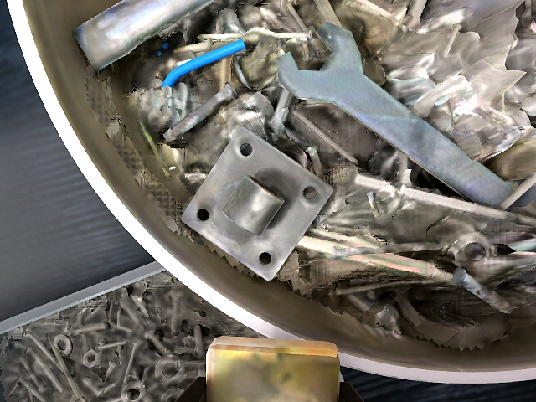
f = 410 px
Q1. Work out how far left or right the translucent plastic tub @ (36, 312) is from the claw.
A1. 0.104m left

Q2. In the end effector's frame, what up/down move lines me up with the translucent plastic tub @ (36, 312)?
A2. 0.024m down

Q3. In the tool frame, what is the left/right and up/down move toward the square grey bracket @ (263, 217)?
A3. 0.004m left and 0.037m up

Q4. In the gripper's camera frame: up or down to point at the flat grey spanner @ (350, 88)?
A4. Up

